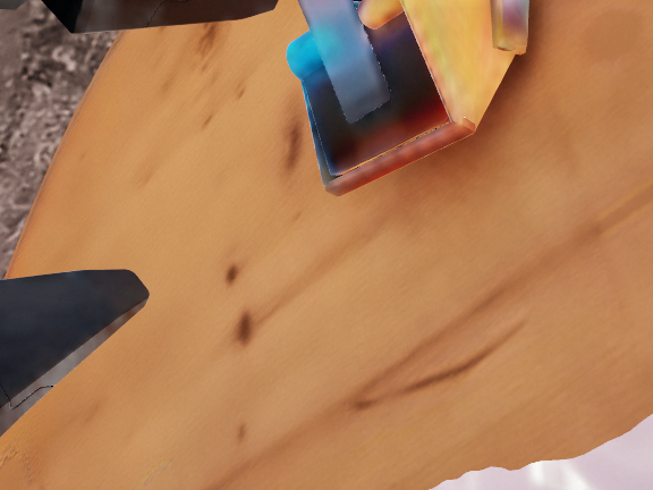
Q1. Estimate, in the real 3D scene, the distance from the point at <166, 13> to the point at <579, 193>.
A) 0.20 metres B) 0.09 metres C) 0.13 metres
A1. C)

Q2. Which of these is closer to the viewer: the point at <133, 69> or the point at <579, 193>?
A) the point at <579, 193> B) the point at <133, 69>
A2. A)

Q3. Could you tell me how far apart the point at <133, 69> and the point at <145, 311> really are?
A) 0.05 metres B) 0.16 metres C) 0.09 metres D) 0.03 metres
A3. B)

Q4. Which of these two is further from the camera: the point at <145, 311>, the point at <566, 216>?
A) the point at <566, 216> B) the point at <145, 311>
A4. B)

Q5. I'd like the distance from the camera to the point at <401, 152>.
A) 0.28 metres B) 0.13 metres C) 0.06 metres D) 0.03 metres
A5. A)

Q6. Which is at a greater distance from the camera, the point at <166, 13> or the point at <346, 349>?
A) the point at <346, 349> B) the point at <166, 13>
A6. A)

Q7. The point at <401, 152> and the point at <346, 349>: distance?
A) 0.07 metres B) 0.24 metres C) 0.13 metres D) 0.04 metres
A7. A)

